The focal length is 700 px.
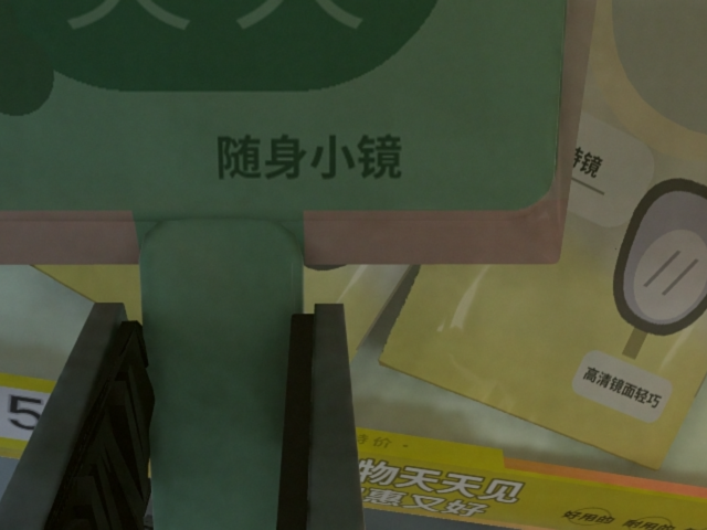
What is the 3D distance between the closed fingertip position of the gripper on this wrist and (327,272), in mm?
109

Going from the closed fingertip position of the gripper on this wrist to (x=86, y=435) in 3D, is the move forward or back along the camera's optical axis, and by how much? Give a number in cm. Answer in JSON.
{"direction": "back", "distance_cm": 2.3}

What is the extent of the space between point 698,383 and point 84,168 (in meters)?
0.21

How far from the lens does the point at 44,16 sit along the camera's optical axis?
0.280 feet

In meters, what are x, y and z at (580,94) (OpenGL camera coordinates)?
(0.030, 0.022, -0.092)

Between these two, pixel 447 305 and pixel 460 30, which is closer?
pixel 460 30

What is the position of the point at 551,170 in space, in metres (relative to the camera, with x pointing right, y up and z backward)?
(0.025, 0.012, -0.091)

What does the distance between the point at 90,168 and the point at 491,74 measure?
0.171 feet

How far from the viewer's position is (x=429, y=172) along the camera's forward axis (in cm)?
9.0

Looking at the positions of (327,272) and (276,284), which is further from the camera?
(327,272)

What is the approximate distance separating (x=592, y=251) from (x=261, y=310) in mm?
147

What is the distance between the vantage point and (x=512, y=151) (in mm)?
90

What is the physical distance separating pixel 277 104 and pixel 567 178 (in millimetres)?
39

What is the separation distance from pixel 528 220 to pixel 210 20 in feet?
0.16

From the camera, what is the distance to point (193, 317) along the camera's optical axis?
0.307 ft

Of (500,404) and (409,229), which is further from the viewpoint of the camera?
(500,404)

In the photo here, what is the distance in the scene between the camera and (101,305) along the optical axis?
92 mm

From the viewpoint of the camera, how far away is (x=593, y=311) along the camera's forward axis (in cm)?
21.7

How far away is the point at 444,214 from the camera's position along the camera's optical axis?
0.300ft

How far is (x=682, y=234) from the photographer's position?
218 millimetres

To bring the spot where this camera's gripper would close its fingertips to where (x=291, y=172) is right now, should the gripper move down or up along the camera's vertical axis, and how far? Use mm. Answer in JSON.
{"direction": "up", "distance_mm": 25}

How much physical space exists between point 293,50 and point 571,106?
37 millimetres

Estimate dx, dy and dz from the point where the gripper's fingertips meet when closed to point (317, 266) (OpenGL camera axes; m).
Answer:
(0.008, 0.013, -0.107)

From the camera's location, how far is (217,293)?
0.305ft

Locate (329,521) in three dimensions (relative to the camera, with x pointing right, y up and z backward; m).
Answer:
(-0.002, -0.025, -0.068)
